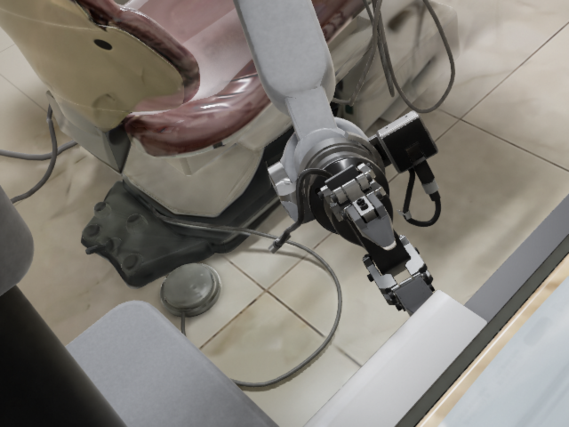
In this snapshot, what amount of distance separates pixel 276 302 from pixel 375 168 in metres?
0.970

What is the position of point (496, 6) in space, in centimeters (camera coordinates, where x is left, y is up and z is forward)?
(-69.9, 68.2, 211.9)

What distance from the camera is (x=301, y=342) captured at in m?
1.397

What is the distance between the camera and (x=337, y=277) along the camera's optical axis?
4.910 ft

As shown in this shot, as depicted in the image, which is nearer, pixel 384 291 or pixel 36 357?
pixel 384 291

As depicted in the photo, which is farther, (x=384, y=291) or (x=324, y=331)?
(x=324, y=331)

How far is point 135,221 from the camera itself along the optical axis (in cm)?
160.3

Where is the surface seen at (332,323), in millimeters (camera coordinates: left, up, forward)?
(-107, -243, 1419)

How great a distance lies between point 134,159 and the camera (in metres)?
1.711

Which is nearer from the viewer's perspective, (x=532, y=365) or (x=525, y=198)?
(x=532, y=365)

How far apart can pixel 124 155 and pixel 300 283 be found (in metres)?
0.491

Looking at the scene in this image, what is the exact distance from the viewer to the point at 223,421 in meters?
1.027

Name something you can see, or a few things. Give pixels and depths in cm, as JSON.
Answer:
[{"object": "grey foot pedal", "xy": [198, 297], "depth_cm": 147.1}]

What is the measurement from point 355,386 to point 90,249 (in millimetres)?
1306

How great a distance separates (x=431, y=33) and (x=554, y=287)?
1636 millimetres

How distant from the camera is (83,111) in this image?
1299mm

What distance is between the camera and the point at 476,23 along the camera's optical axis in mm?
2073

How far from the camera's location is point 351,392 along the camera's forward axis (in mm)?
352
